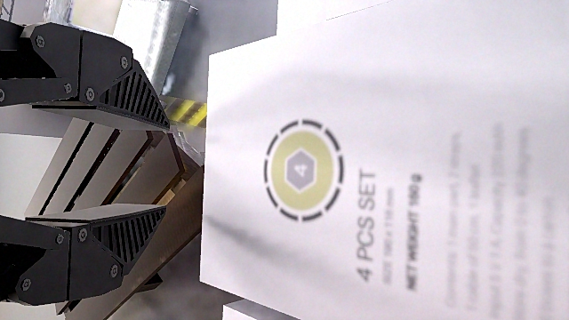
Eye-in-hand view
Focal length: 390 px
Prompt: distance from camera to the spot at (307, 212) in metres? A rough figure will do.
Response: Close to 0.15 meters.

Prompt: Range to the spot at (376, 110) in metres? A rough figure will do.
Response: Somewhere near 0.13 meters.

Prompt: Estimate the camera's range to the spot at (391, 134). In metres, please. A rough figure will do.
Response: 0.12 meters.

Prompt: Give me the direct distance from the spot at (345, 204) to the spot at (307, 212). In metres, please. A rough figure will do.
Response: Estimated: 0.02 meters.

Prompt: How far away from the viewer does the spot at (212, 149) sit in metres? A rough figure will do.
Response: Depth: 0.19 meters.

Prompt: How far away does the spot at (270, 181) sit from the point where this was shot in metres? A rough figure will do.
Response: Approximately 0.16 meters.

